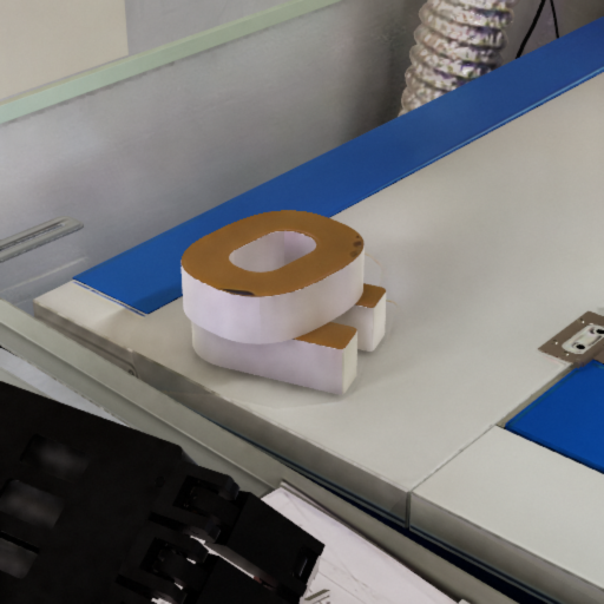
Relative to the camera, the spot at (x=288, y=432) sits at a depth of 1.3 m.
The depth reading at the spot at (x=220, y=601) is 0.6 m.
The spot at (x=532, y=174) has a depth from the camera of 1.8 m.
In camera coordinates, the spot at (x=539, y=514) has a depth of 1.2 m.
